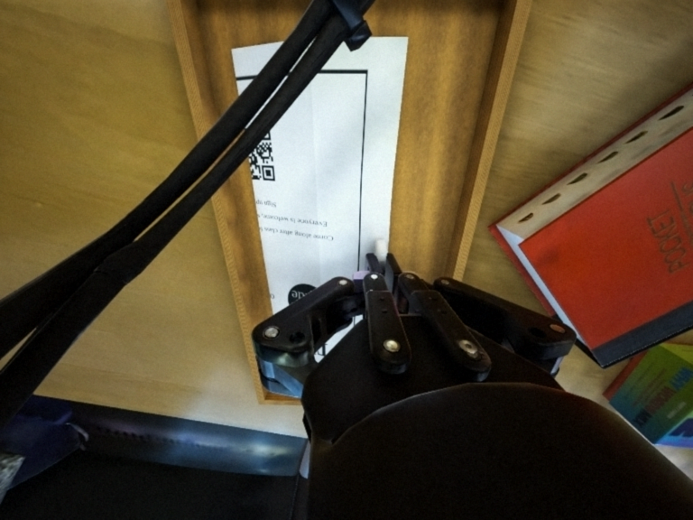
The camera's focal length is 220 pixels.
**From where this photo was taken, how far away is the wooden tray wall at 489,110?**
14.1 cm

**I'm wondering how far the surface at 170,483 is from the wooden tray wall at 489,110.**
148.4 cm

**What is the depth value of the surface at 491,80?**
14.0 cm

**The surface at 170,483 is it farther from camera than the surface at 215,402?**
yes

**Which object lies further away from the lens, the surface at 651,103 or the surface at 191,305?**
the surface at 191,305

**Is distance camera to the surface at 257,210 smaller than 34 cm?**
yes

